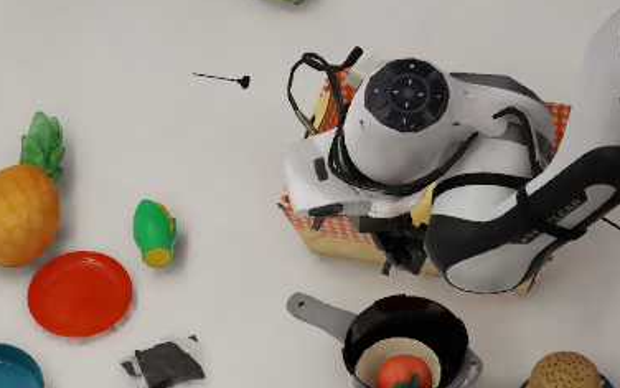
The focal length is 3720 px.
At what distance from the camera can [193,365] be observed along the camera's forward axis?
3545 millimetres

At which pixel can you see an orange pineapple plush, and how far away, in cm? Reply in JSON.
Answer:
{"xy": [14, 217], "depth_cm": 358.5}

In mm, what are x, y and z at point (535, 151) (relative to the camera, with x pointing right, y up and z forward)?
(190, 36, 3144)

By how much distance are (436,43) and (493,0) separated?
8.0cm

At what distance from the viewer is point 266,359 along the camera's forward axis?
11.640 ft

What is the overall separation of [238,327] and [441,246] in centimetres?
48.9

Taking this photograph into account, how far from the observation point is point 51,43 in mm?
3808

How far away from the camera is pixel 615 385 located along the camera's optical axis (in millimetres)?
3495

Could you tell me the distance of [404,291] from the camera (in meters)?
3.582

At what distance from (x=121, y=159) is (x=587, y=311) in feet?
1.649

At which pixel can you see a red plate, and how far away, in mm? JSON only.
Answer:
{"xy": [73, 307], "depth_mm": 3600}

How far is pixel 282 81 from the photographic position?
375.2 centimetres

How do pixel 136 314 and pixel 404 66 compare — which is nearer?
pixel 404 66

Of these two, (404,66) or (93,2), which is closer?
(404,66)

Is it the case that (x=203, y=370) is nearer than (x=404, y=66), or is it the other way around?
(x=404, y=66)

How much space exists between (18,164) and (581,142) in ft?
2.763

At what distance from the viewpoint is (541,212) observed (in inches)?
119.97

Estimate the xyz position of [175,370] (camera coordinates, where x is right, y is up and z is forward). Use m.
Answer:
(-0.128, -0.168, 3.542)

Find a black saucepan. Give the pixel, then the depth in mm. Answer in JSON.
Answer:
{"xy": [432, 331], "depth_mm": 3506}

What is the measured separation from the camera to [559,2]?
12.413 feet
